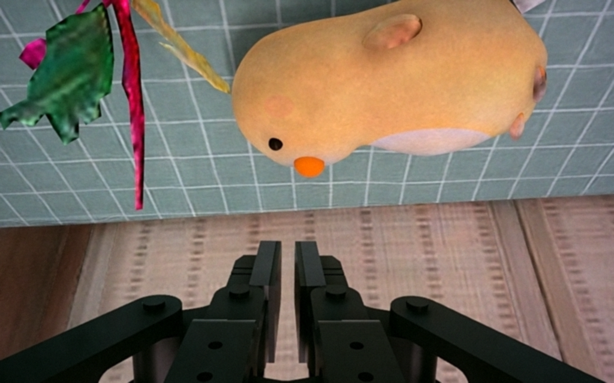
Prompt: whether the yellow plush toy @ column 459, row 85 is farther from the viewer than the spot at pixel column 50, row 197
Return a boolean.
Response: false

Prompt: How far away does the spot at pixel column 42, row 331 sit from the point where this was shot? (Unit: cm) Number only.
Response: 50.5

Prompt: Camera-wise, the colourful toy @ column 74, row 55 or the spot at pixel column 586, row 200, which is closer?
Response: colourful toy @ column 74, row 55

